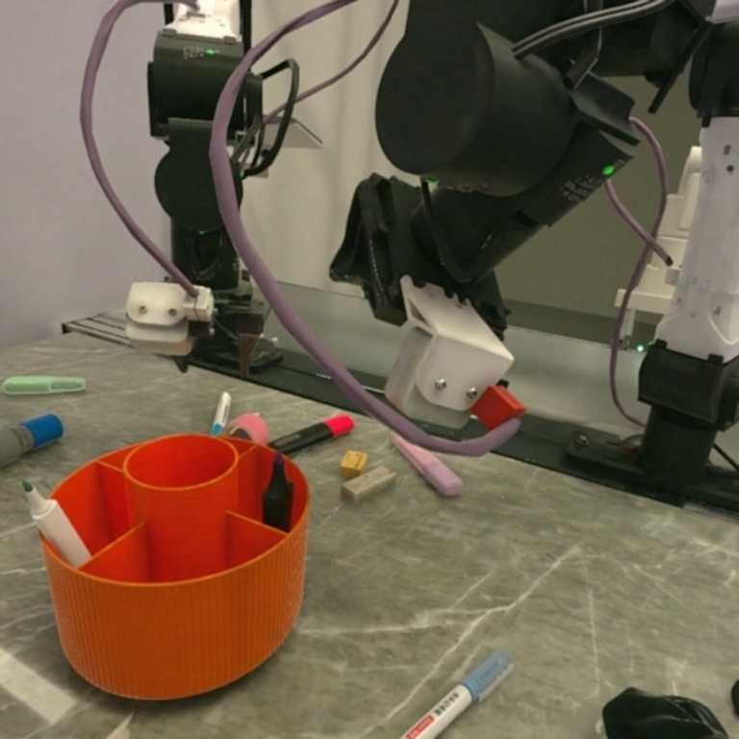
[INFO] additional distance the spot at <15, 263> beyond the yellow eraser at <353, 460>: 0.29m
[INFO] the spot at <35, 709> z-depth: 0.29m
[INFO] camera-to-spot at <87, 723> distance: 0.28m
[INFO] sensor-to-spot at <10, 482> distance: 0.48m
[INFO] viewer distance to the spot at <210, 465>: 0.35m
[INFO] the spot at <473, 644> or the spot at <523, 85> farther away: the spot at <473, 644>
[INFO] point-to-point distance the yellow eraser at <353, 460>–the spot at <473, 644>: 0.22m
